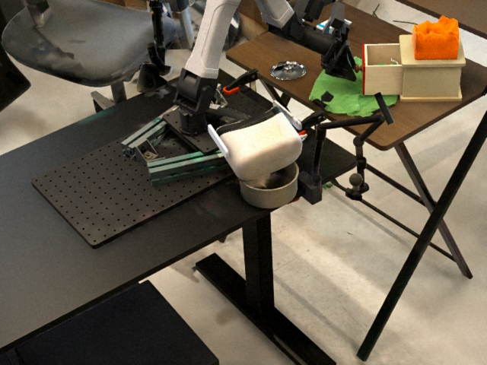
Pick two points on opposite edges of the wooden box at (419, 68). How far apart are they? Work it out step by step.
Actual span ≈ 26.5 cm
Opposite edges: (354, 68), (461, 68)
Span in the image = 461 − 354 = 107 px
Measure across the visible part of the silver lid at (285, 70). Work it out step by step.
Actual span ≈ 9.9 cm
Opposite edges: (270, 70), (306, 70)
Span in the image = 306 − 270 = 36 px
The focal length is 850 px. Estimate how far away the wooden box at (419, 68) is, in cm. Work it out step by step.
Distance = focal length × actual span / span in the image = 850 × 26.5 / 107 = 210.5 cm
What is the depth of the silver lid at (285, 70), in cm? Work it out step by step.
Distance = focal length × actual span / span in the image = 850 × 9.9 / 36 = 233.8 cm
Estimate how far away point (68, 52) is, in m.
2.881
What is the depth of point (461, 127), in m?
3.202
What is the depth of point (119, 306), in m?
2.289
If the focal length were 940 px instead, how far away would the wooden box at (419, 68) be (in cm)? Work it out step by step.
Distance = focal length × actual span / span in the image = 940 × 26.5 / 107 = 232.8 cm
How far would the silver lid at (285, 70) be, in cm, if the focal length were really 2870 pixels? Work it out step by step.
Distance = focal length × actual span / span in the image = 2870 × 9.9 / 36 = 789.2 cm
